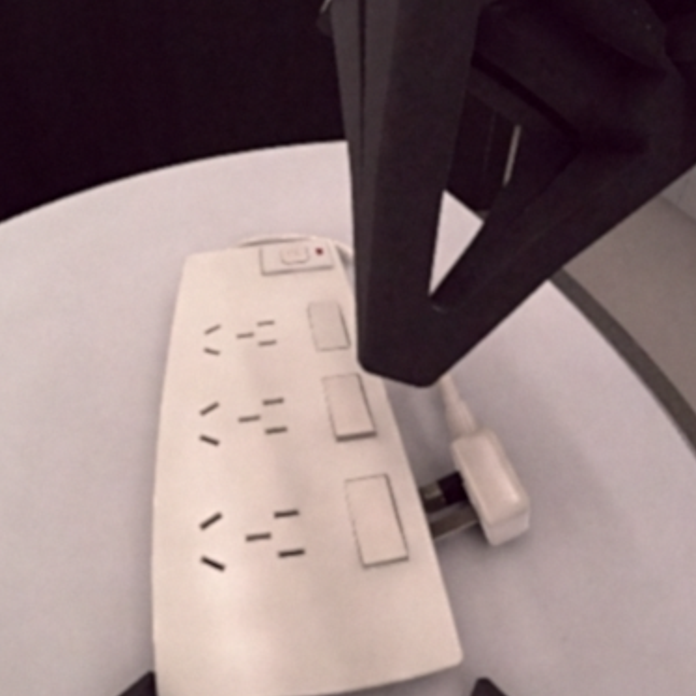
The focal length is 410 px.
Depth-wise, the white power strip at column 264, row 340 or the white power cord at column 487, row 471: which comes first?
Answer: white power cord
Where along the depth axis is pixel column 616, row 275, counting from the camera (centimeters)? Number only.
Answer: 151.1
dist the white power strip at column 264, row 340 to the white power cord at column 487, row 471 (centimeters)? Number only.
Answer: 10.2
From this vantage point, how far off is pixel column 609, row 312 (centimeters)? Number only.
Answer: 130.1
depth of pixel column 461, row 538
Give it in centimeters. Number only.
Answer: 13.6
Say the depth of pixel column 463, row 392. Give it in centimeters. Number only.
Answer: 18.7
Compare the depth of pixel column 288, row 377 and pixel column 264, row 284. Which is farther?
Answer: pixel column 264, row 284
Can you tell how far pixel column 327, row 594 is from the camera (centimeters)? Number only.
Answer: 9.9
